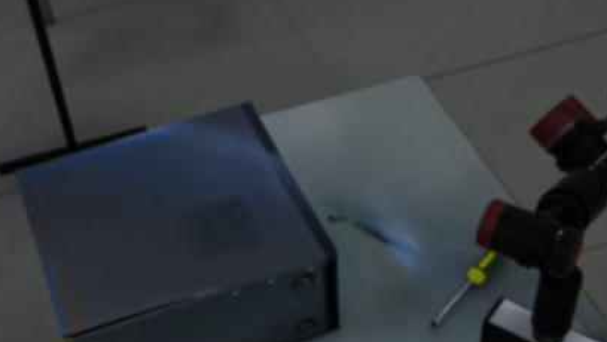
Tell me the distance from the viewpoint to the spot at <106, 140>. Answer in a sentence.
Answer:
Its depth is about 2.88 meters.
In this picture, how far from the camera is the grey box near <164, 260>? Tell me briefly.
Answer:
1.31 meters from the camera.
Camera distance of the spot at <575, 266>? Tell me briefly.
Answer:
Roughly 1.04 meters from the viewpoint.
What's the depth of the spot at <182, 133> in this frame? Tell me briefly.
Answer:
Maybe 1.50 meters.
